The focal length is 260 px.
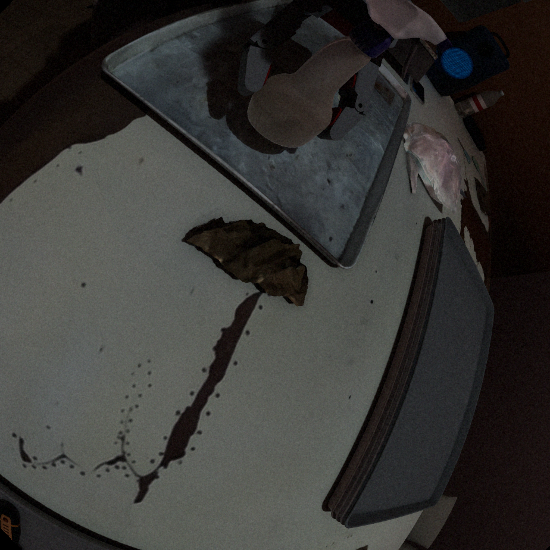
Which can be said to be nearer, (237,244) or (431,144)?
(237,244)

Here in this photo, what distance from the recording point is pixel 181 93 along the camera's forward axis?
278mm

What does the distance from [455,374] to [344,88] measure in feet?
2.120

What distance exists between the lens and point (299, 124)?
0.242 meters

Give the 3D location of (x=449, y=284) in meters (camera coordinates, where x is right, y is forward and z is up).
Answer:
(0.395, 0.509, -0.022)

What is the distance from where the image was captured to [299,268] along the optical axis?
30.5 centimetres

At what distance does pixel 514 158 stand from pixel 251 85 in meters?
1.793

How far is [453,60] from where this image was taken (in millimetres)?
649

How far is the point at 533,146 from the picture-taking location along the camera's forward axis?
2.889 feet

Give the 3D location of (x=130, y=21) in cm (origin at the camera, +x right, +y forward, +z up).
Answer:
(-27.0, 26.7, 45.8)

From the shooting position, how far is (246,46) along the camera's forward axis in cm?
20.9

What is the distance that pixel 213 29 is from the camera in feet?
1.006

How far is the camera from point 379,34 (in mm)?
134

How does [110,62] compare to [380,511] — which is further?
[380,511]

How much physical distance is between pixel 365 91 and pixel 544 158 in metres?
1.722

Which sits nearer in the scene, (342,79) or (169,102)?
(342,79)

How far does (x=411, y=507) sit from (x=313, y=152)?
2.590 ft
